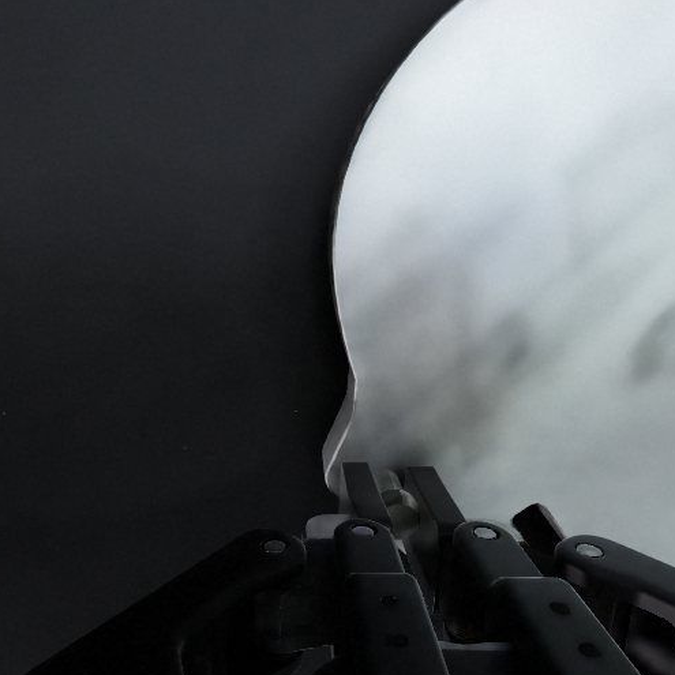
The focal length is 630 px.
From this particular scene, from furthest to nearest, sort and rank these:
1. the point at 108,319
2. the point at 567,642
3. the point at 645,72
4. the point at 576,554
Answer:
the point at 108,319 > the point at 645,72 > the point at 576,554 > the point at 567,642

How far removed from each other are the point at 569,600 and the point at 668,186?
110mm

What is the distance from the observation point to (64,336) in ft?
0.59

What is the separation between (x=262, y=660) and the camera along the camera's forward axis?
11.4 centimetres

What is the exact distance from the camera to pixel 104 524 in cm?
19.0

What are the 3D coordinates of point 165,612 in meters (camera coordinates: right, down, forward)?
(-0.027, 0.043, 0.092)

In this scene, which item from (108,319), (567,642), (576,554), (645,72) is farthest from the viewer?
(108,319)

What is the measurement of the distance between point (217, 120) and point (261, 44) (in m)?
0.02

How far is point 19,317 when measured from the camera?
0.581 feet

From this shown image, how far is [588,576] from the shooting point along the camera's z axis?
11.5 cm

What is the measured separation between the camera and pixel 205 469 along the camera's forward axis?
0.19 meters

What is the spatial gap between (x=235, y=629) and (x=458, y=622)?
45mm

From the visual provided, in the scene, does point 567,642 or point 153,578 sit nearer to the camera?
point 567,642

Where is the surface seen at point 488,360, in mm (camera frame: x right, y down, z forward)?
(38, 7, 168)

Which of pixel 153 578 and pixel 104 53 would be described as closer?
pixel 104 53

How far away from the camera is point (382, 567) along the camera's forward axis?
0.11m

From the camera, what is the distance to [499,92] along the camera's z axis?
157 mm

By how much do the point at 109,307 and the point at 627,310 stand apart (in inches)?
5.46

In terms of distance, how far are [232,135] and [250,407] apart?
0.08 m

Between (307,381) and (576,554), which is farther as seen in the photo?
(307,381)

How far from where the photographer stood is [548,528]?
201mm

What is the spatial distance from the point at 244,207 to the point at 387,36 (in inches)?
2.20

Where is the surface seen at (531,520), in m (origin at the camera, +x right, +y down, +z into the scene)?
(0.060, 0.058, 0.200)
